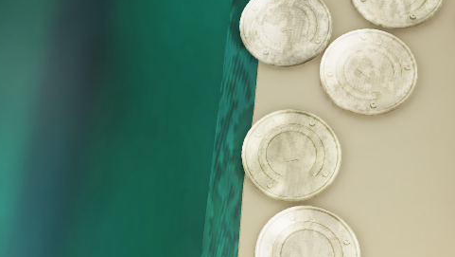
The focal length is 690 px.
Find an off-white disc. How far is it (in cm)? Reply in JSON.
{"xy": [274, 38], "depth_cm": 86.3}
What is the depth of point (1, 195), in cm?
85.1
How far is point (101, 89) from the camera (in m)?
0.89
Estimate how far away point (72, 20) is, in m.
0.93
